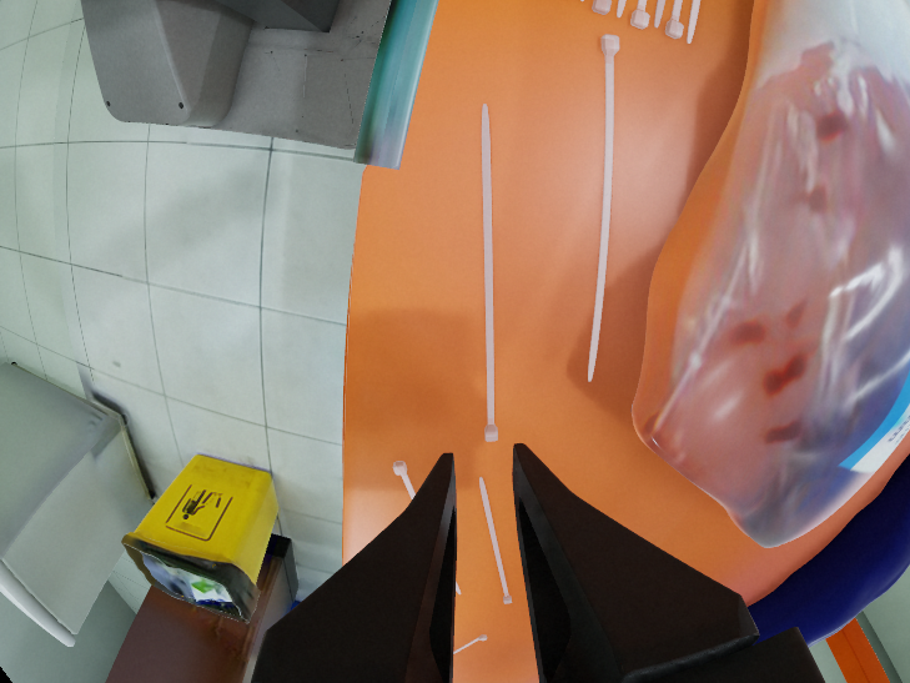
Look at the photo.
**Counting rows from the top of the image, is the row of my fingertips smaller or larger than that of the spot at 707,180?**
The row number is larger for the fingertips.

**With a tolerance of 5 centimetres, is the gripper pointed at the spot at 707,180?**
no

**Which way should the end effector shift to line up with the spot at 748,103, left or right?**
Should be right.

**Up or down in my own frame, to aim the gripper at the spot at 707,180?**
The gripper should go up.

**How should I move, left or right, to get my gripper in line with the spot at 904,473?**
It's right for the spot at 904,473.

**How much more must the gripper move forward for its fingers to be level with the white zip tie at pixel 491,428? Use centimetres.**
About 1.6 centimetres.

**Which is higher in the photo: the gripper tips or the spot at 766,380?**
In the photo, the spot at 766,380 appears higher than the gripper tips.

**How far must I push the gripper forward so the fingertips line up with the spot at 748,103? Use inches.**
Approximately 0.3 inches.

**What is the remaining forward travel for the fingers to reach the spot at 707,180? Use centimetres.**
Roughly 1.3 centimetres ahead of the tips.

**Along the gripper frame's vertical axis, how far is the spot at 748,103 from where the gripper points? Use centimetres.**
Move the gripper 10.2 centimetres up.

